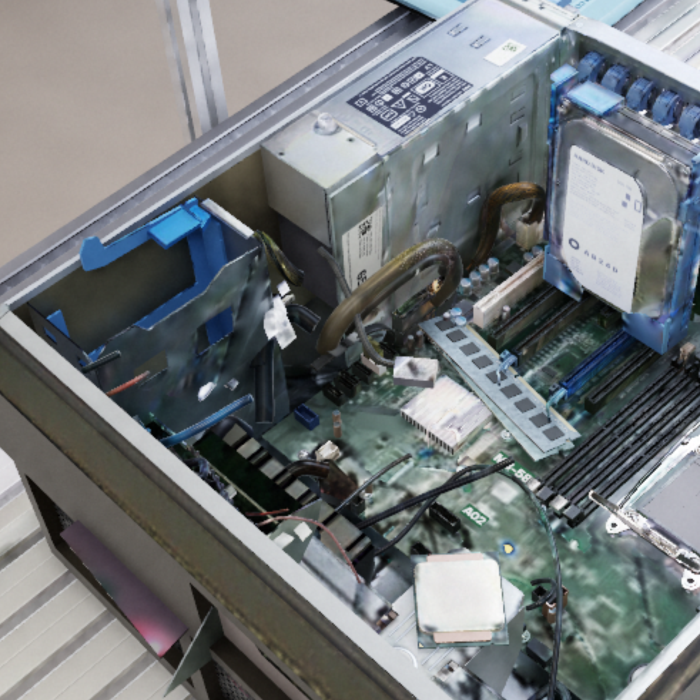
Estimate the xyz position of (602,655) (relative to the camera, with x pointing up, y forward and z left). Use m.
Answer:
(-0.168, 0.755, -0.139)

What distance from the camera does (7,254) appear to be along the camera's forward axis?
2.008m

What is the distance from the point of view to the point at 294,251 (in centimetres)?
89.9

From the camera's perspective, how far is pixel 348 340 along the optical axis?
33.80 inches

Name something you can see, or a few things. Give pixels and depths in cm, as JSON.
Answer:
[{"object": "hard drive", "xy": [619, 228], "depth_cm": 83.9}, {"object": "cpu chip", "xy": [465, 618], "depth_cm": 67.8}, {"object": "ram stick", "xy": [461, 350], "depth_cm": 89.7}]

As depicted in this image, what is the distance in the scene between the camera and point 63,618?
0.822 metres

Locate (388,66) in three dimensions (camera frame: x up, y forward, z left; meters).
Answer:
(0.183, 0.884, -0.025)

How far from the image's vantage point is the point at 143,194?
42.76 inches

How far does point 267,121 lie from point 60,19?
140.5cm

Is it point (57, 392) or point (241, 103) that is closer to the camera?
point (57, 392)

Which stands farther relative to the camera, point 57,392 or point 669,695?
point 57,392

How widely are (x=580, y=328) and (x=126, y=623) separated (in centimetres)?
35.3

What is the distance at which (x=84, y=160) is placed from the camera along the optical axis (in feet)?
7.016

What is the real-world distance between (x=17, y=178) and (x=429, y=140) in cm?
139.5

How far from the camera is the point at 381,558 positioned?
822 mm

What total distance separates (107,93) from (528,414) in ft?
5.078

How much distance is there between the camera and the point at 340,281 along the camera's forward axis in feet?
2.780

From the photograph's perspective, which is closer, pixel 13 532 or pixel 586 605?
pixel 586 605
